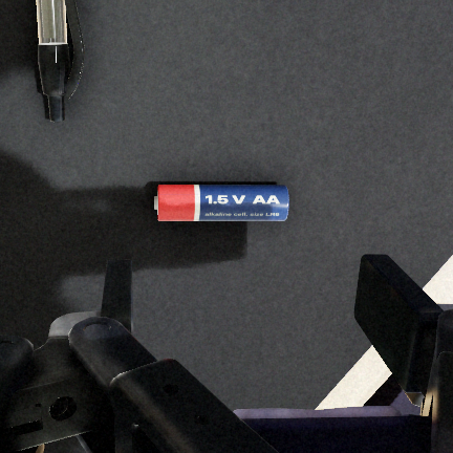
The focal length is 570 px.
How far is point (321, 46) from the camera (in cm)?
20.5
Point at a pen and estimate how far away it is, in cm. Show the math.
Location: (51, 62)
Endpoints: (37, 61), (83, 60)
Size in the image = √((83 - 37)² + (61 - 60)²) = 46 px
True size ≈ 1.6 cm
Depth = focal length · true size / size in the image = 570 · 1.6 / 46 = 19.8 cm
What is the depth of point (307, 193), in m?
0.226
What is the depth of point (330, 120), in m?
0.215
